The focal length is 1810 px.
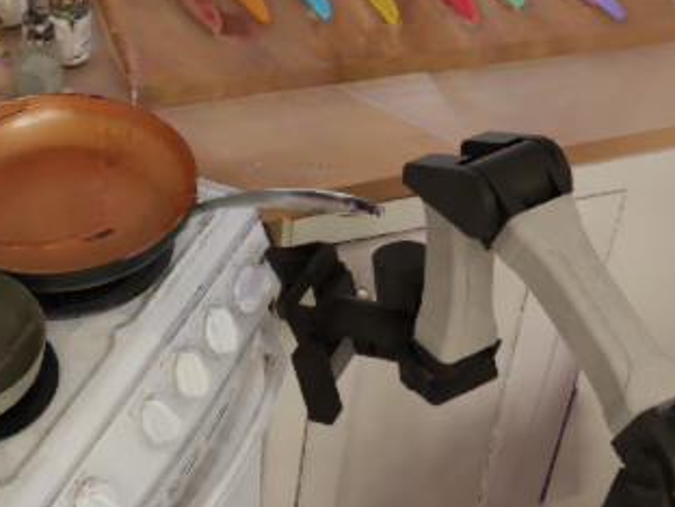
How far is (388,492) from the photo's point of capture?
2.403 metres

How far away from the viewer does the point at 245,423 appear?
6.776 ft

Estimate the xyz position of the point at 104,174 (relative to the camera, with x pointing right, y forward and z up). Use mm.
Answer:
(-251, 1945, 85)

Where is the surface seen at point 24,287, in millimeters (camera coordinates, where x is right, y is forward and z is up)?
(-308, 1767, -33)

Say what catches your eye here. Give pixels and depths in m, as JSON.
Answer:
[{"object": "oven temperature knob", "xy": [102, 499], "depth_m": 1.662}]

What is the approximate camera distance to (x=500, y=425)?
2.383m

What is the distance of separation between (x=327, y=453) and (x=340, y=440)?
0.083 feet

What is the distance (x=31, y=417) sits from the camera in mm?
1700

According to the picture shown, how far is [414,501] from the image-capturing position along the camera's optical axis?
2437 mm

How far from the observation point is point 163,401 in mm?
1785

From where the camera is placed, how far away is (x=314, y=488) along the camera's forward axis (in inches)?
91.81

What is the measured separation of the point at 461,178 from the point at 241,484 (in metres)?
0.714

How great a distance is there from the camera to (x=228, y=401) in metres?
1.954

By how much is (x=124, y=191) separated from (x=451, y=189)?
0.495 m

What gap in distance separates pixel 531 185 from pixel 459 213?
0.065 m
